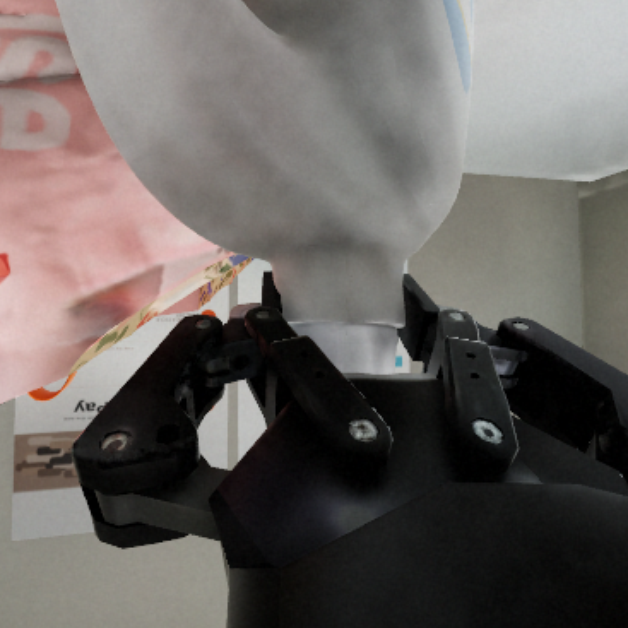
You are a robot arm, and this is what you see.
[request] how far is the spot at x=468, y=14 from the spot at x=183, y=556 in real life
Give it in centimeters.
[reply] Around 95.7 cm.
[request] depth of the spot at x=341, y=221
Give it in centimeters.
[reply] Close to 11.5 cm.
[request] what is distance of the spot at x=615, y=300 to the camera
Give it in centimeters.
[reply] It's about 100.2 cm away.
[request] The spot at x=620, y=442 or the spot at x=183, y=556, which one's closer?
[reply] The spot at x=620, y=442 is closer to the camera.
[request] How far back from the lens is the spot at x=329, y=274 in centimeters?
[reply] It's roughly 13.0 cm from the lens.
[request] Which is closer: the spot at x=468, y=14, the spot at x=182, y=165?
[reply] The spot at x=182, y=165 sits closer.
